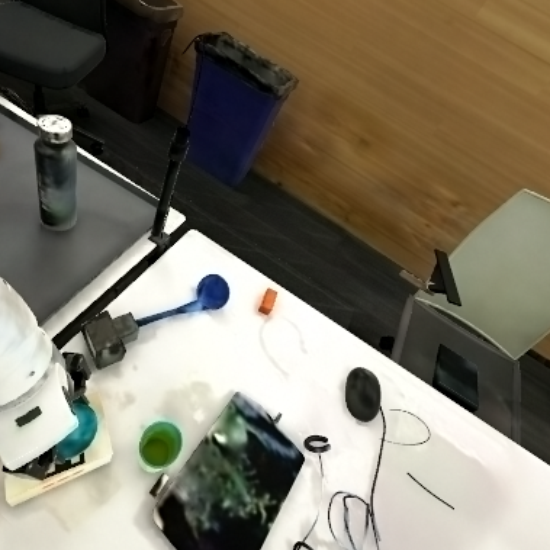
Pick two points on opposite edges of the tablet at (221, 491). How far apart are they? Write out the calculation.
Physical span ≈ 17.7 cm
Edges: (184, 465), (271, 527)
Span in the image = √((271 − 184)² + (527 − 465)²) = 107 px
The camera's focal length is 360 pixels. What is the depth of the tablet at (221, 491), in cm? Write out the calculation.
Distance from the camera = focal length × physical span ÷ span in the image = 360 × 17.7 ÷ 107 = 59.6 cm
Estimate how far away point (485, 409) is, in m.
1.352
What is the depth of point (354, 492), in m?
0.693
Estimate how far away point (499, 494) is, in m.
0.801
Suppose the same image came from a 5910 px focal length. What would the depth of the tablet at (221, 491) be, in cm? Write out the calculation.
Distance from the camera = focal length × physical span ÷ span in the image = 5910 × 17.7 ÷ 107 = 977.6 cm
